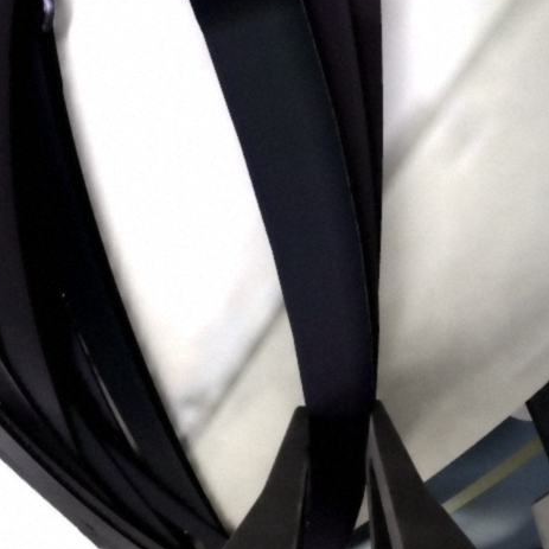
### Should the hand be moved left or right to match up with the black strap seen at (40, 132)?
left

### How far is the black strap seen at (40, 132) beyond where the jaws currently end, along the gripper axis? Round it.
0.02 m

